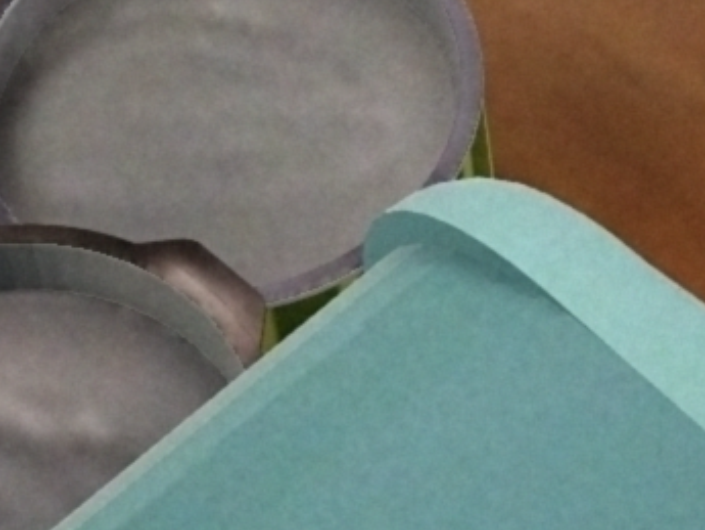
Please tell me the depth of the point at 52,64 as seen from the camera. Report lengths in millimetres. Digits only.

549

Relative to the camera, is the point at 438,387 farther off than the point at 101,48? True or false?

false

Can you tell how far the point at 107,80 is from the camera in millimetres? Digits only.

546

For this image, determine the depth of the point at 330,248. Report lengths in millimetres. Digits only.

530

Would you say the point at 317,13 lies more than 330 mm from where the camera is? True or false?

true

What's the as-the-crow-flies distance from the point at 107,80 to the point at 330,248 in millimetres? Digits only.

38

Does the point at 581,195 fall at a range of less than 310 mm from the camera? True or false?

false

